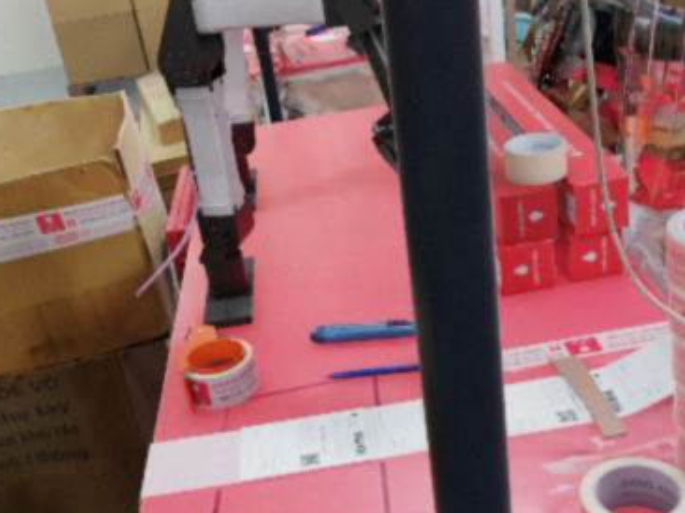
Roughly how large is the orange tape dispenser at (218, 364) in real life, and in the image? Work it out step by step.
Actual size ≈ 9.7 cm
Endpoints: (180, 373), (254, 356)
Size in the image = sqrt((254 - 180)^2 + (373 - 356)^2) = 76 px
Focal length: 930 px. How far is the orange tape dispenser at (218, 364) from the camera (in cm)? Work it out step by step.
Distance = focal length * actual size / size in the image = 930 * 9.7 / 76 = 118.7 cm
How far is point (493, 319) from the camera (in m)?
0.387
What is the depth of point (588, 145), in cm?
140.0
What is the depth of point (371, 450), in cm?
107.4
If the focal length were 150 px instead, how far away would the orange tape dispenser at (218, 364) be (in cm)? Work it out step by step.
Distance = focal length * actual size / size in the image = 150 * 9.7 / 76 = 19.1 cm
